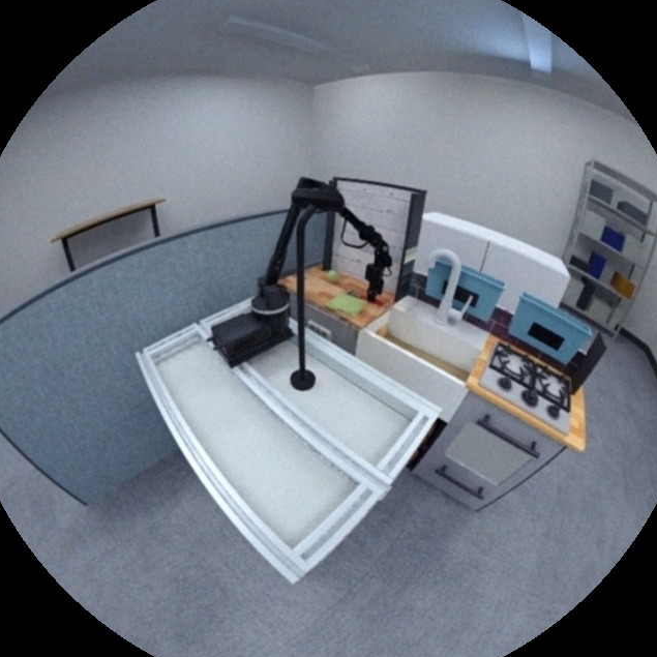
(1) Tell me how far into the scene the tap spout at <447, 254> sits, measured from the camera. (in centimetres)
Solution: about 63.2 cm
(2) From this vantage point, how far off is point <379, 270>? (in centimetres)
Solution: about 72.0 cm
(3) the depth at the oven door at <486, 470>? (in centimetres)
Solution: about 59.4 cm
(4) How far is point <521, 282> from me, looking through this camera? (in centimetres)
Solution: about 97.5 cm
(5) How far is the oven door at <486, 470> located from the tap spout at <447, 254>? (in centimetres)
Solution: about 65.8 cm
